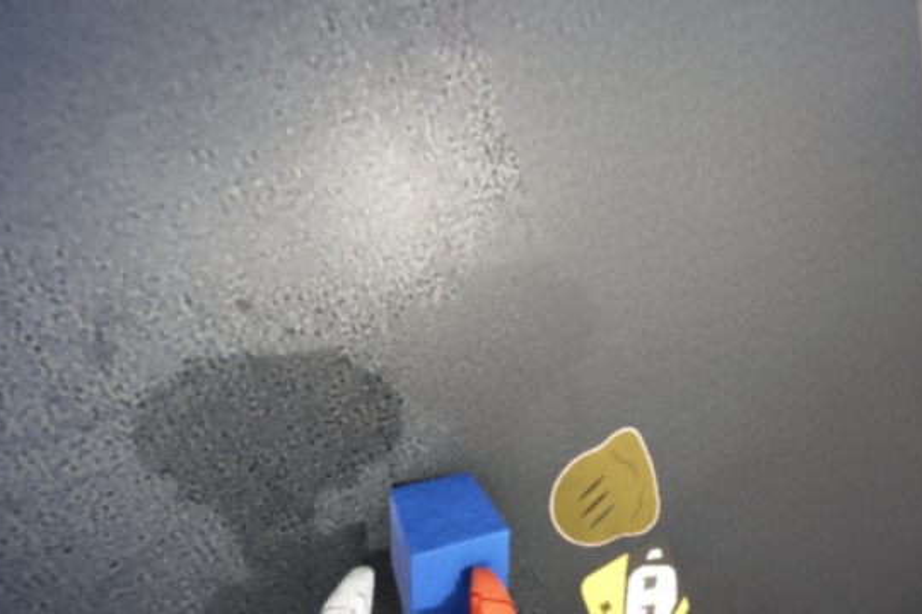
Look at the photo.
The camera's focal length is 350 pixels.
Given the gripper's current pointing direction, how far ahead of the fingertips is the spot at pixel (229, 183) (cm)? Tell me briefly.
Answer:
I'd say 3.3 cm.
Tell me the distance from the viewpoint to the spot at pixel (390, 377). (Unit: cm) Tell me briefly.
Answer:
It's 11.7 cm away.
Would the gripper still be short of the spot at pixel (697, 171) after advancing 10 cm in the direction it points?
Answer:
Nope.
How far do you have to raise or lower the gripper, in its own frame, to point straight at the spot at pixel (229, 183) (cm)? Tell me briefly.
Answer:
Around 10.6 cm up, I think.
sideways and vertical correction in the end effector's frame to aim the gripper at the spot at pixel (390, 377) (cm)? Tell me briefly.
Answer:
Go 1.1 cm left and 4.4 cm up.
